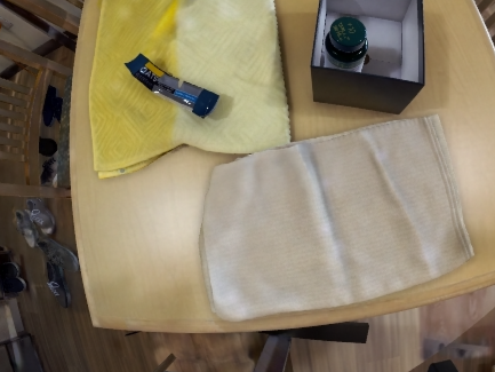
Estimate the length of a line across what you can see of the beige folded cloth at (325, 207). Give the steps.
True span ≈ 22.2 cm
Opposite edges: (310, 138), (347, 305)
Span in the image = sqrt((347 - 310)^2 + (305 - 138)^2) = 171 px
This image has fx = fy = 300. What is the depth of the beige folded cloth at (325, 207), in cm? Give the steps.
Depth = focal length * true span / span in the image = 300 * 22.2 / 171 = 38.9 cm
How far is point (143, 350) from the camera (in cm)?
117.5
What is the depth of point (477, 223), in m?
0.356
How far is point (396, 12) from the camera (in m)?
0.367
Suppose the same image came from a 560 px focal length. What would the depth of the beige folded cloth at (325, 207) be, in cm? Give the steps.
Depth = focal length * true span / span in the image = 560 * 22.2 / 171 = 72.7 cm
